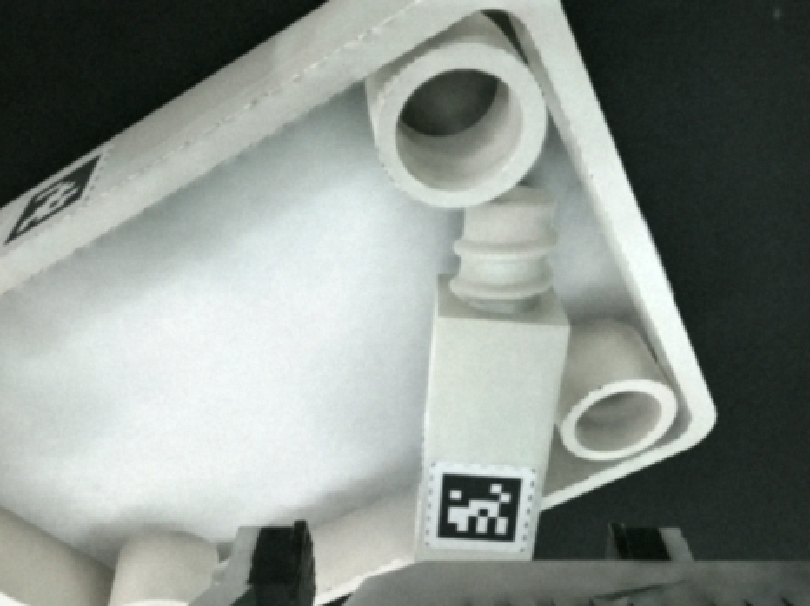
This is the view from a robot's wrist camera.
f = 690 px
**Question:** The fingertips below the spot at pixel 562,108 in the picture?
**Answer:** yes

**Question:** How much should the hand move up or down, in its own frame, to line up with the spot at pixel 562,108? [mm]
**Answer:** up: 87 mm

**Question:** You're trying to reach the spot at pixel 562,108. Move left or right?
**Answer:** right

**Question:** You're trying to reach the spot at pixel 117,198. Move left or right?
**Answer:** left

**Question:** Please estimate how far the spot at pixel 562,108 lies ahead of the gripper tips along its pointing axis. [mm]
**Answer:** 23 mm

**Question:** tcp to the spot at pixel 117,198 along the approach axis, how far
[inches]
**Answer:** 0.6 in

